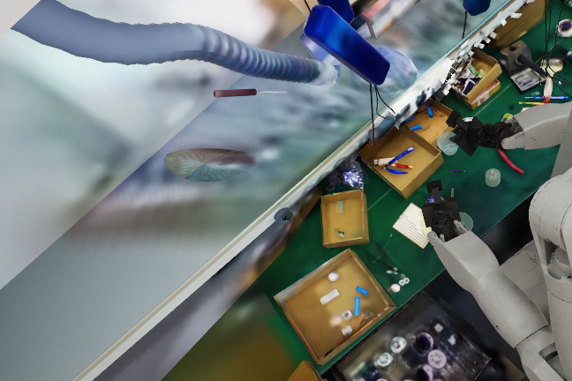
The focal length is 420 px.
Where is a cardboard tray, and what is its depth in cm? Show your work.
Position in the image: (309, 314)
Edges: (296, 331), (375, 279)
Apparent span = sqrt((375 - 296)**2 + (331 - 279)**2) = 95 px
True span ~ 31.5 cm
Distance = focal length * true span / apparent span = 420 * 31.5 / 95 = 139.3 cm
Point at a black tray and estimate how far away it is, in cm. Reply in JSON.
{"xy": [417, 316], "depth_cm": 171.3}
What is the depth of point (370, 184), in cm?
153.3
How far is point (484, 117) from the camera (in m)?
1.47
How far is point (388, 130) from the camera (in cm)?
104.0
